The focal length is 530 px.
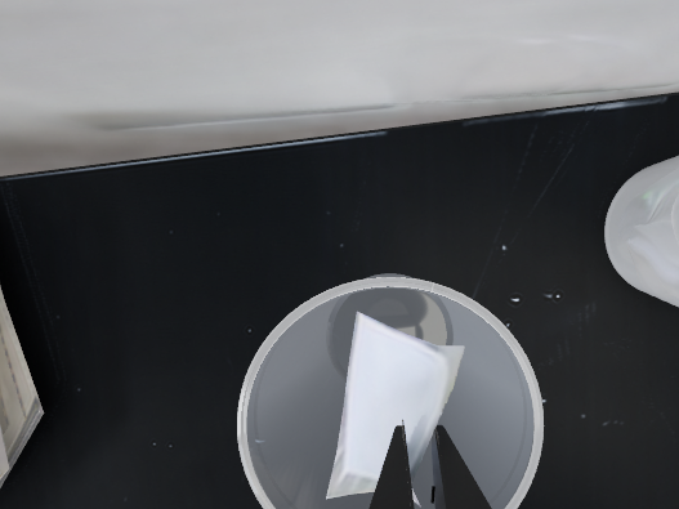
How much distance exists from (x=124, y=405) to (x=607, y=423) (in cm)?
23.6

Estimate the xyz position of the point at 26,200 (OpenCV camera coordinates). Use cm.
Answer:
(-14.5, -2.4, 26.0)

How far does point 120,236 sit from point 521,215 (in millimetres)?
189

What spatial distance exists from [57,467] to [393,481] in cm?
25.3

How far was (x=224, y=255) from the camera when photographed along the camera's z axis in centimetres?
25.6

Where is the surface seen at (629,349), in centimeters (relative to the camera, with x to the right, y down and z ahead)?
(14.0, 4.6, 24.5)

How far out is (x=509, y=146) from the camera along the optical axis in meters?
0.243

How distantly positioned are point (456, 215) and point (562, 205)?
5.0cm

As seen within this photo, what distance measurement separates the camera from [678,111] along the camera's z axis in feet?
0.778

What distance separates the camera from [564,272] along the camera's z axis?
0.245 meters

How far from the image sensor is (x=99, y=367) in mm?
263

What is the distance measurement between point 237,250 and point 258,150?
1.88 inches

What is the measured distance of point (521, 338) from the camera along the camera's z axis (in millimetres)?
248

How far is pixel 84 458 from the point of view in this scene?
0.874 feet

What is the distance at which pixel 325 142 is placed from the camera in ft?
0.818

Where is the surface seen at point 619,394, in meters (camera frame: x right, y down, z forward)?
(0.136, 0.069, 0.246)

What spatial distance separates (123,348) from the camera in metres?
0.262

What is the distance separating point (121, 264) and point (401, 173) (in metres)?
0.139
